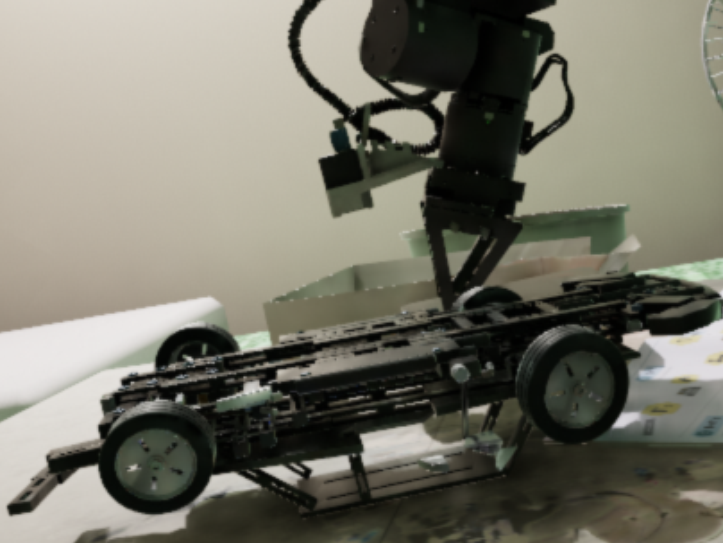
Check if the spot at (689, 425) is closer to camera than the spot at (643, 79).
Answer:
Yes.
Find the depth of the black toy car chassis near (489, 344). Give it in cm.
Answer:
46.5
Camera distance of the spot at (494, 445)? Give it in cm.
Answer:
41.5
